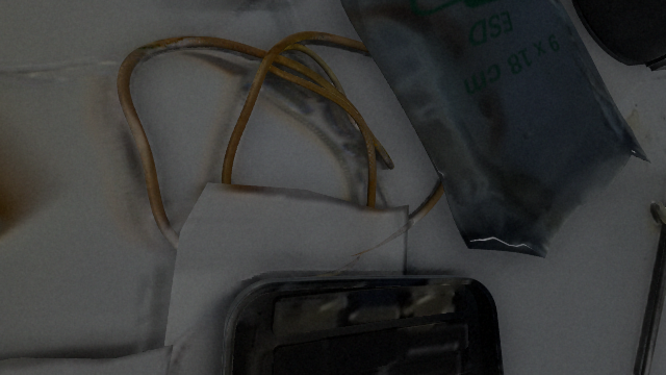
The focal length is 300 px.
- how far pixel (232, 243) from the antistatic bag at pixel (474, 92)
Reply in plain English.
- Straight line: 8.4 cm.
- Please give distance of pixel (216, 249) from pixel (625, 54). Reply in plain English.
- Close to 18.8 cm.
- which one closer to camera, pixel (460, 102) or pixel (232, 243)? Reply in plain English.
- Pixel (232, 243) is nearer the lens.
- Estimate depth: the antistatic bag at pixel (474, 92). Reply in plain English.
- That's 9.4 cm.
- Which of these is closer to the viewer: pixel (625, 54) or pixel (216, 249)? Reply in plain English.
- Pixel (216, 249), I think.
